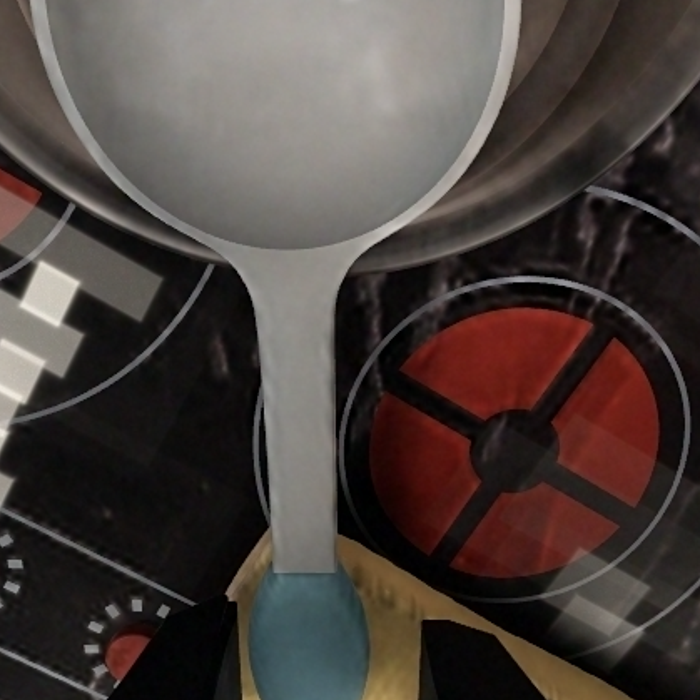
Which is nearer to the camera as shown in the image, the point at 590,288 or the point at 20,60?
the point at 20,60

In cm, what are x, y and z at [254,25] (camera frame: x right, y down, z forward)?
(-1.0, -3.3, 5.9)

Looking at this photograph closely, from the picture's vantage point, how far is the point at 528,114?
0.282 feet

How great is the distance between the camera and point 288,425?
2.74 inches

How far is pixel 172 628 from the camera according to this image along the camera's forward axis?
0.275ft

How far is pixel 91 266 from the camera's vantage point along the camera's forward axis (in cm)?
9.2

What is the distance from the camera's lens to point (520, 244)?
93mm

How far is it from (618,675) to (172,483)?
3.70 inches

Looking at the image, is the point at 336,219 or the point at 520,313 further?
the point at 520,313

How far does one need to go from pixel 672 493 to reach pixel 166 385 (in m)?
0.091

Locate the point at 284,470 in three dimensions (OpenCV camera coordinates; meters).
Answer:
(-0.008, 0.015, 0.072)

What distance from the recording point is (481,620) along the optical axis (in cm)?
10.3

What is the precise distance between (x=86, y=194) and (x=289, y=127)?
2.3 centimetres

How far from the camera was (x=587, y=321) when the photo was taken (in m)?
0.096

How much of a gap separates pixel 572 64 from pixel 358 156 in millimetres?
43

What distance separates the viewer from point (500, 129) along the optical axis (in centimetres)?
8.7
